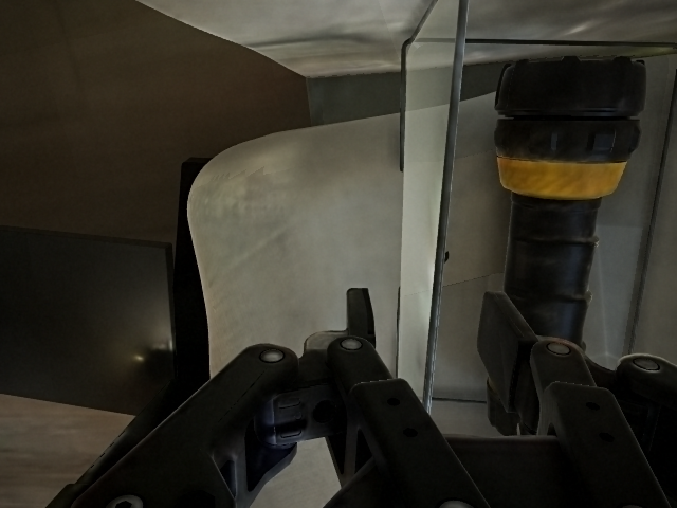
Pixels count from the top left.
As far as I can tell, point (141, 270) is 66 cm from the camera.
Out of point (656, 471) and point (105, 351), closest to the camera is point (656, 471).
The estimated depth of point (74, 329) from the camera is 71 cm.
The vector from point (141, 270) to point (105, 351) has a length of 15 cm.
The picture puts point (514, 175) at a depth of 25 cm.
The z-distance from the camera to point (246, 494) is 11 cm.
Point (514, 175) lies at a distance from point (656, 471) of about 16 cm.
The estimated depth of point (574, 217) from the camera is 25 cm.
